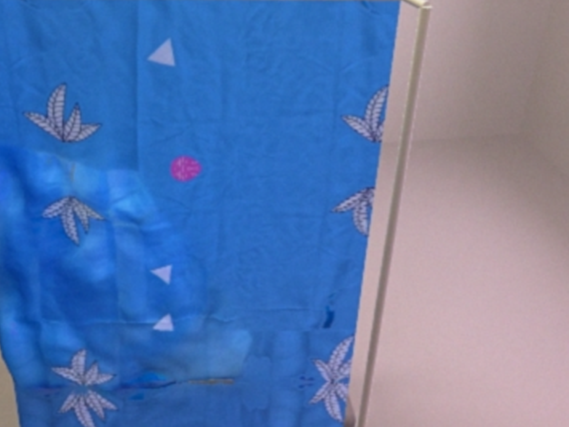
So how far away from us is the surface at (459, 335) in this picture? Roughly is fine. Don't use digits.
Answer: three hundred thirty-four centimetres
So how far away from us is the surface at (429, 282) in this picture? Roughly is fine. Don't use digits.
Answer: three hundred sixty-four centimetres
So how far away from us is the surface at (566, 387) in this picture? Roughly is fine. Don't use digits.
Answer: three hundred eleven centimetres
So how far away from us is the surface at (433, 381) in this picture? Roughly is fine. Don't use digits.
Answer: three hundred nine centimetres
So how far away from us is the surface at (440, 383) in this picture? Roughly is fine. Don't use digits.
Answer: three hundred eight centimetres
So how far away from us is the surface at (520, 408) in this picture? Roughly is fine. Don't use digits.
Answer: two hundred ninety-nine centimetres
